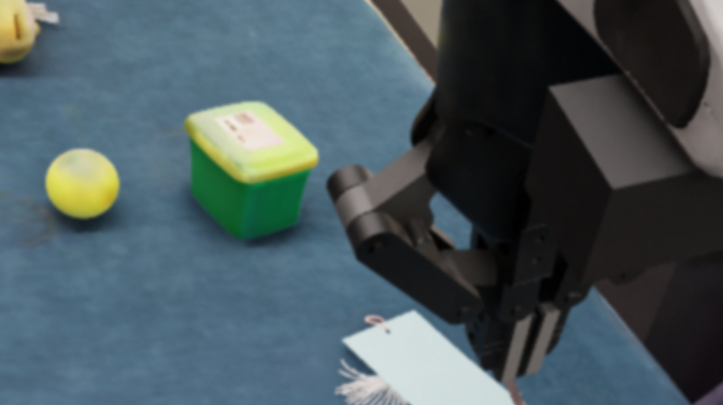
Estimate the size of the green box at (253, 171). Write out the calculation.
True size ≈ 10.6 cm
Opposite edges: (246, 101), (261, 235)
Size in pixels = √((261 - 246)² + (235 - 101)²) = 135 px
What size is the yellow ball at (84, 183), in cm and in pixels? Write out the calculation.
True size ≈ 5.0 cm
Opposite edges: (45, 183), (118, 183)
Size in pixels = 118 - 45 = 73 px
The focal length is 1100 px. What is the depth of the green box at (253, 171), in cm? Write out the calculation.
Depth = focal length · true size / size in pixels = 1100 · 10.6 / 135 = 86.4 cm
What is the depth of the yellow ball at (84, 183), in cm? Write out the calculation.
Depth = focal length · true size / size in pixels = 1100 · 5.0 / 73 = 75.3 cm
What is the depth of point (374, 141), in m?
0.976
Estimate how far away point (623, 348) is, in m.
0.816
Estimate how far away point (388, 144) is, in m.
0.976
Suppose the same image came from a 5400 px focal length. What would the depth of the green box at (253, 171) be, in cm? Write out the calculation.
Depth = focal length · true size / size in pixels = 5400 · 10.6 / 135 = 424.0 cm
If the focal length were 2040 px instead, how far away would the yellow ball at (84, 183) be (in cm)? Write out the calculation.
Depth = focal length · true size / size in pixels = 2040 · 5.0 / 73 = 139.7 cm
